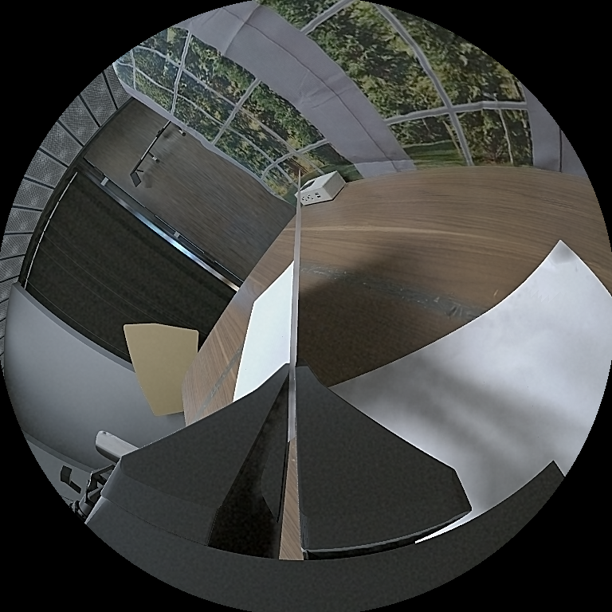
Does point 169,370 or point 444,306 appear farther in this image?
point 169,370

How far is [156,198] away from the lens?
1.191m

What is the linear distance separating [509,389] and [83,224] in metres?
2.093

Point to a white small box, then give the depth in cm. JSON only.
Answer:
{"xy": [326, 189], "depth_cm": 45.6}

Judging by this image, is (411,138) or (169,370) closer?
(411,138)

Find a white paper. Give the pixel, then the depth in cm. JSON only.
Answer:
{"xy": [276, 309], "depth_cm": 27.4}

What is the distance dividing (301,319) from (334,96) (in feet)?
1.271

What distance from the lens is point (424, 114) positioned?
189mm

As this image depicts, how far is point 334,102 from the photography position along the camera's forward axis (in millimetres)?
249

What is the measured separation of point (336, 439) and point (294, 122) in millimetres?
524

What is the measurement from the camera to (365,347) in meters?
0.222

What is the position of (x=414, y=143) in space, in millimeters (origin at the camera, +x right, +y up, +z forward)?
(186, 277, 258)

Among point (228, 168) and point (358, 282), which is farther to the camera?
point (228, 168)

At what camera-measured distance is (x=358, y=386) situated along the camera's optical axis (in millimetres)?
198

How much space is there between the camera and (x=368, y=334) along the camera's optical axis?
0.227 m

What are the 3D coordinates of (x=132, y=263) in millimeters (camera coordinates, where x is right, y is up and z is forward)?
(-1301, 320, 1216)

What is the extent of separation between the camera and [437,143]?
0.226m

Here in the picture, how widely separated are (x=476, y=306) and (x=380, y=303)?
0.109m

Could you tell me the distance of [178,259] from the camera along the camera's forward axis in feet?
4.757
